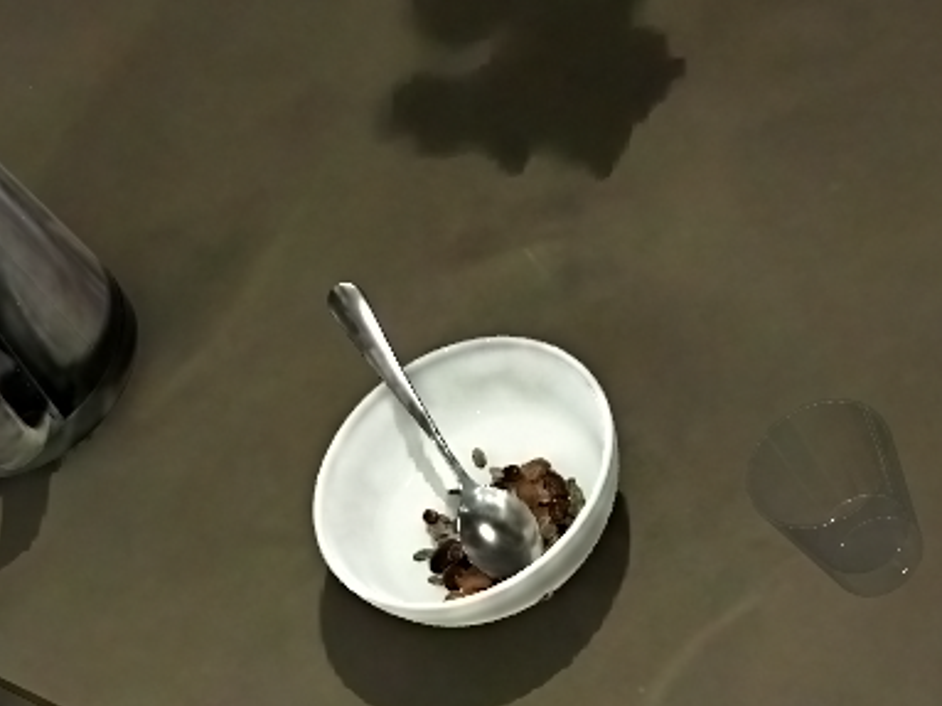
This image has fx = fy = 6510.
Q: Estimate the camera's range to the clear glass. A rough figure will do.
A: 3.2 m
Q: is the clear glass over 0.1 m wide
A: no
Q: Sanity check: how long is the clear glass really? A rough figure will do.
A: 0.1 m
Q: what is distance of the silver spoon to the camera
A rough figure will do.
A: 3.3 m
